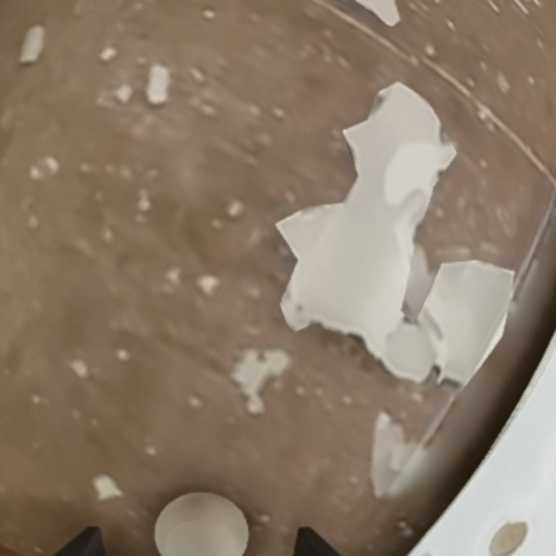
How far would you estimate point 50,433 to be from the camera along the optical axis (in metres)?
0.09

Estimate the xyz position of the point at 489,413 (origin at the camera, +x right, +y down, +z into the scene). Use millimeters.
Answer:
(68, 39, 114)

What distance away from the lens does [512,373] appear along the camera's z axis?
0.12 metres

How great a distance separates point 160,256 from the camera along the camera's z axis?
98mm

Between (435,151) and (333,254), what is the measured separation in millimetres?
44

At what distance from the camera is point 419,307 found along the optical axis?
11.0 cm

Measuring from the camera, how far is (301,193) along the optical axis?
104mm

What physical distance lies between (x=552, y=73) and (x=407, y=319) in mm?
117

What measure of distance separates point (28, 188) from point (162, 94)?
4.3cm

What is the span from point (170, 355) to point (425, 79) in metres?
0.11

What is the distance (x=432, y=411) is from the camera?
11.0 cm

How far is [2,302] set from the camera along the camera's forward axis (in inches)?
3.59

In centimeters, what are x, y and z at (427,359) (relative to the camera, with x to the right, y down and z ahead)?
(4.2, 2.1, 10.8)

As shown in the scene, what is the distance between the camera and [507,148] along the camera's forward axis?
0.12m

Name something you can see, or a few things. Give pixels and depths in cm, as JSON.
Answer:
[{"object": "big flake", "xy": [334, 241], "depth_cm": 10.3}, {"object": "white sheet", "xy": [533, 530], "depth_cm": 9.6}]
